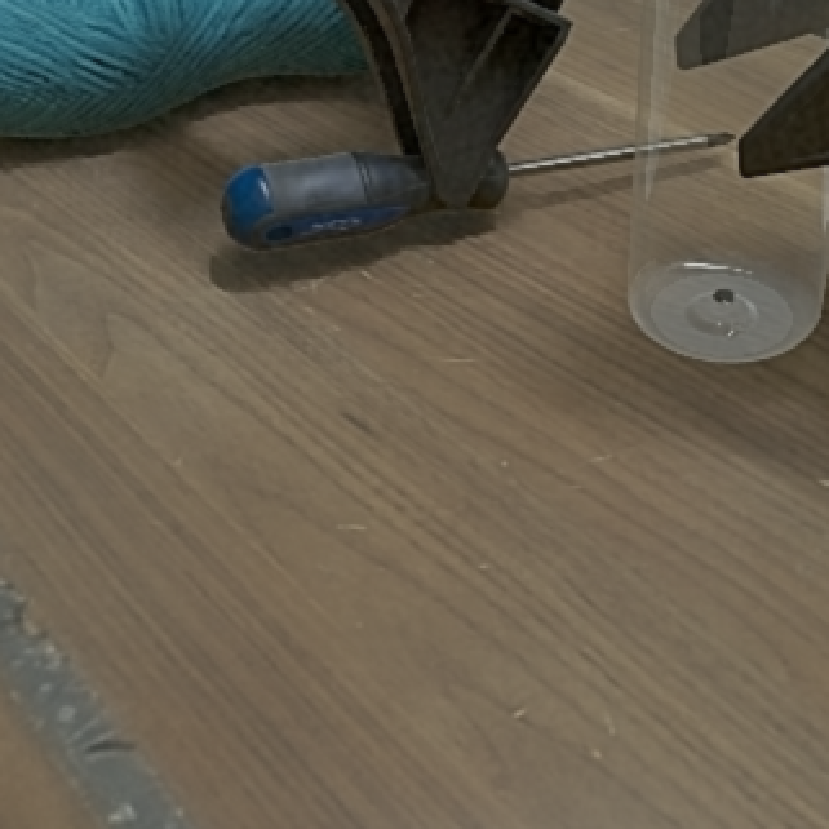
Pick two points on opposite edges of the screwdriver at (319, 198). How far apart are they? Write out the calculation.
Real size ≈ 8.2 cm
Endpoints: (222, 215), (430, 181)
Size in pixels = √((430 - 222)² + (215 - 181)²) = 211 px
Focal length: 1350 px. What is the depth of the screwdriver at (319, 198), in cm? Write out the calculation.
Distance = focal length × real size / size in pixels = 1350 × 8.2 / 211 = 52.5 cm
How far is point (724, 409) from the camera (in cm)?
44.0
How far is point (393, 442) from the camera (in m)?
0.447
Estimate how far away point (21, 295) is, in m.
0.543
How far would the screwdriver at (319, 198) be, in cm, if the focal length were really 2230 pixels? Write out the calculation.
Distance = focal length × real size / size in pixels = 2230 × 8.2 / 211 = 86.7 cm
